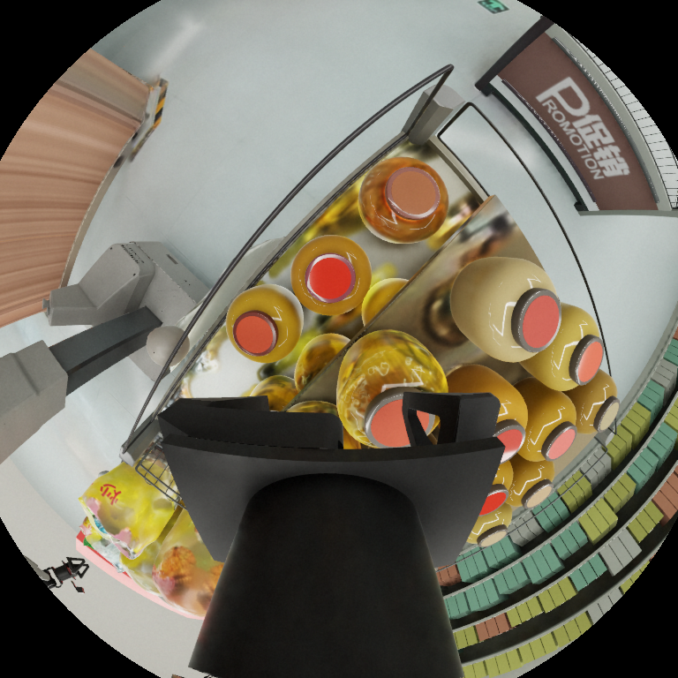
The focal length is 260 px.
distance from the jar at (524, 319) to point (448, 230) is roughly 11.9 inches
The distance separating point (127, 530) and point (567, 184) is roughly 94.3 inches.
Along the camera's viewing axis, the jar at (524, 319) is 8.4 inches out.
